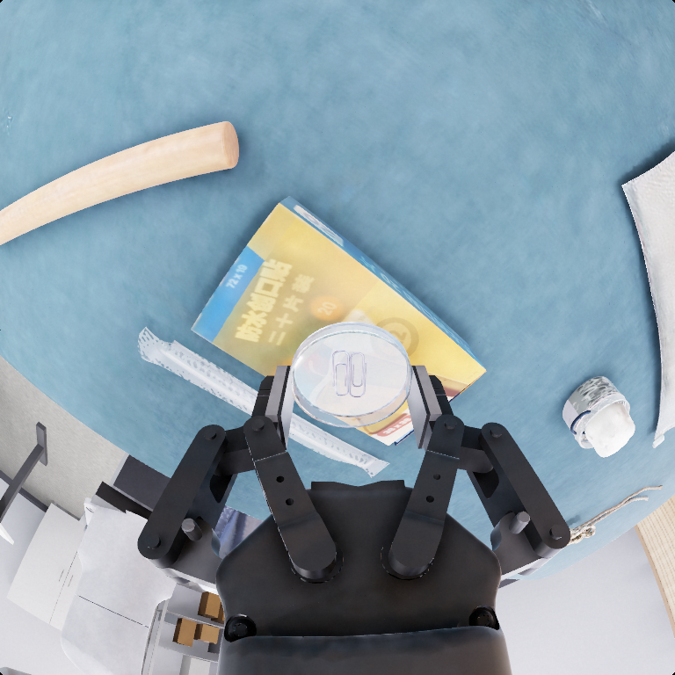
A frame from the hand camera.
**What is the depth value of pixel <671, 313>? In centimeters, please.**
roughly 16.7 cm

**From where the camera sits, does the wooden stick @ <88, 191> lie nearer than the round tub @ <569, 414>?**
yes

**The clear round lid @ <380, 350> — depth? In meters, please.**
roughly 0.157 m

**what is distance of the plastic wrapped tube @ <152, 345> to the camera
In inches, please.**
roughly 7.8 in

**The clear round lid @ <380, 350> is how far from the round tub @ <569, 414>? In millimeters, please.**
roughly 206 mm

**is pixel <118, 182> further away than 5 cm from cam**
yes

